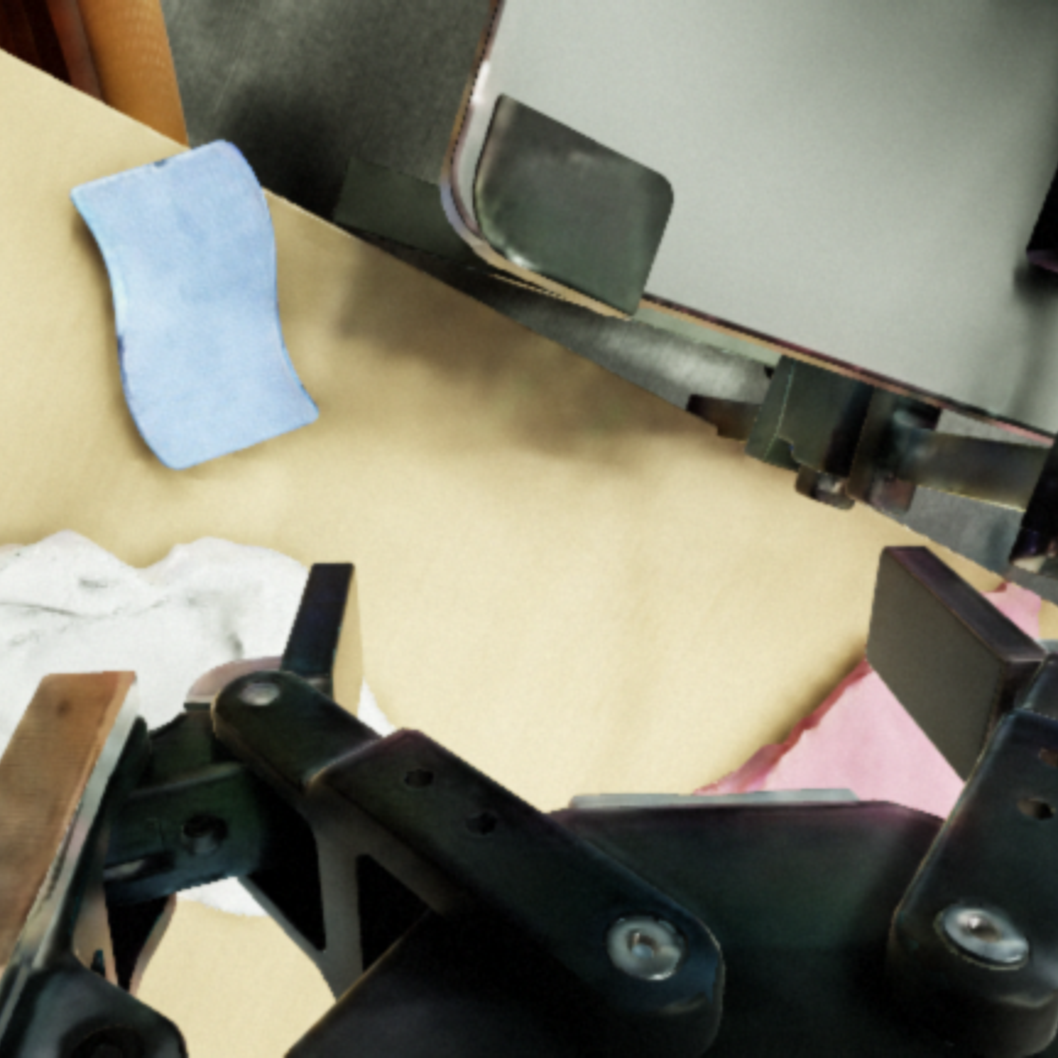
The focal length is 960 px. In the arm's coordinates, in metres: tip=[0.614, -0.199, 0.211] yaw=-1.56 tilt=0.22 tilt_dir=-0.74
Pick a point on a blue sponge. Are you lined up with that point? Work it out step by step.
Blue sponge: pixel (180, 253)
Spot straight below the gripper: (435, 418)
Gap right in the picture ≈ -0.094 m
Gap up in the picture ≈ 0.067 m
Picture right, in the arm's axes = (cos(yaw), sin(yaw)) = (cos(-1.56), sin(-1.56)) = (0.011, -1.000)
Picture up, in the arm's axes = (-sin(yaw), cos(yaw)) = (1.000, 0.011)
Move = gap right × picture right + gap up × picture up = -0.094 × (0.011, -1.000) + 0.067 × (1.000, 0.011) = (0.066, 0.095) m
Goal = tip + move = (0.614, -0.199) + (0.066, 0.095) = (0.680, -0.104) m
Distance to move = √(0.066² + 0.095²) = 0.116 m
Lined up (within 0.02 m)? 0.116 ≥ 0.02, so no
